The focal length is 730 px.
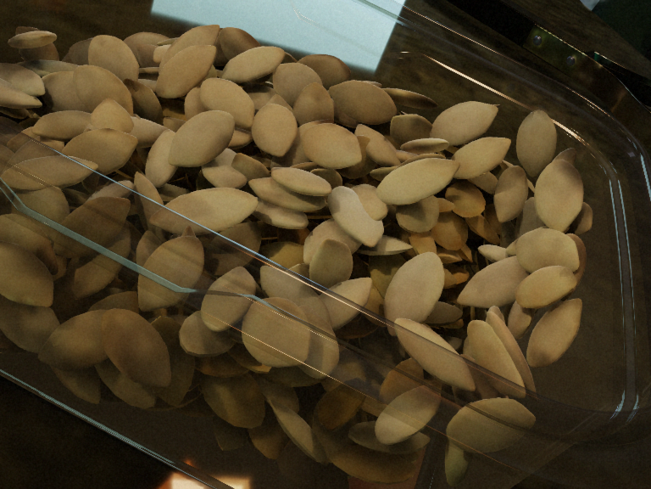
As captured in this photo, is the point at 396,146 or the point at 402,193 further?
the point at 396,146

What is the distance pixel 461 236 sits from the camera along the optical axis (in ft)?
0.59

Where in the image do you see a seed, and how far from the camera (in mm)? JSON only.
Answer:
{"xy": [357, 217], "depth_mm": 157}

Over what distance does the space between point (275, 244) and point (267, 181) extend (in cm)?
1.4

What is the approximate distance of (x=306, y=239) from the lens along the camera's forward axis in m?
0.15

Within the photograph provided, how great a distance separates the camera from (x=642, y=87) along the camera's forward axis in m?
0.42

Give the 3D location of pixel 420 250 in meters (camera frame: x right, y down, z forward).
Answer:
(0.021, 0.001, 0.164)

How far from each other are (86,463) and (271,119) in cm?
8.6

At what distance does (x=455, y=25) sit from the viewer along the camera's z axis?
1.488ft

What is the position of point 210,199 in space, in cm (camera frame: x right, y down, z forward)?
(-2.4, -0.9, 14.9)

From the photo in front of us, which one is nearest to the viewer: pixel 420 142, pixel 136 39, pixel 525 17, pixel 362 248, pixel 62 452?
pixel 62 452

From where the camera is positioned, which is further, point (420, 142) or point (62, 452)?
point (420, 142)

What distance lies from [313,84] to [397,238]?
0.146 feet

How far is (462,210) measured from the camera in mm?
178

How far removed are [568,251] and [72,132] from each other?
114mm

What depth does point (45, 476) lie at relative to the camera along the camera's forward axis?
13.3 centimetres

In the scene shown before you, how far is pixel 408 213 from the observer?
0.542 feet

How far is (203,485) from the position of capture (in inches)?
5.64
